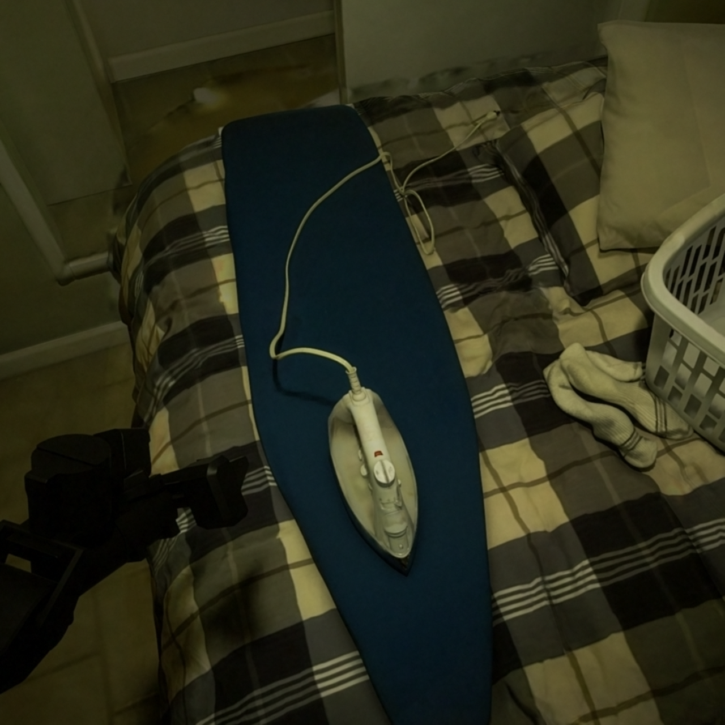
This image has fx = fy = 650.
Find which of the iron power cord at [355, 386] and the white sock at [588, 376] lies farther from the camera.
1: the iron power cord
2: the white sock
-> 2: the white sock
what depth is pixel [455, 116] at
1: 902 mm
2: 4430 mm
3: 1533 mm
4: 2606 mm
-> 3: 1533 mm
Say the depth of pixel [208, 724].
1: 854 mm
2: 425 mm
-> 1: 854 mm
